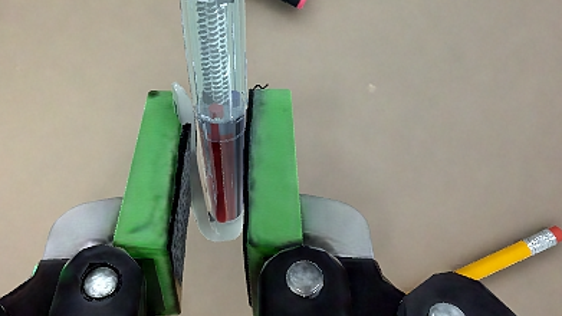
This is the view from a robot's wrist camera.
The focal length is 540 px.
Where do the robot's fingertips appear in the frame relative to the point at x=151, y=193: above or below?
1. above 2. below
1.
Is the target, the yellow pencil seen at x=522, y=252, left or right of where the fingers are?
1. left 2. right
2.
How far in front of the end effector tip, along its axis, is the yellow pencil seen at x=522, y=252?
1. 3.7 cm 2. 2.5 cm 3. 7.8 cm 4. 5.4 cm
4.
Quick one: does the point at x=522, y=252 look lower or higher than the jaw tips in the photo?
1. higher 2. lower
2.
